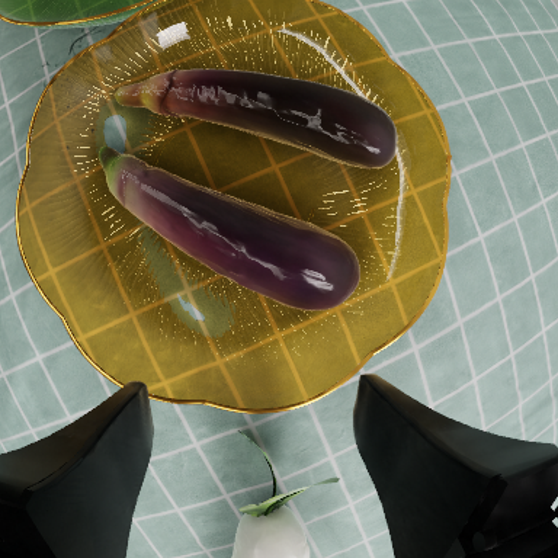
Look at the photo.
Of the white radish at column 253, row 536 and point column 7, row 448, which do my fingertips lie closer to? Return JSON.
Answer:
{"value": "white radish at column 253, row 536"}
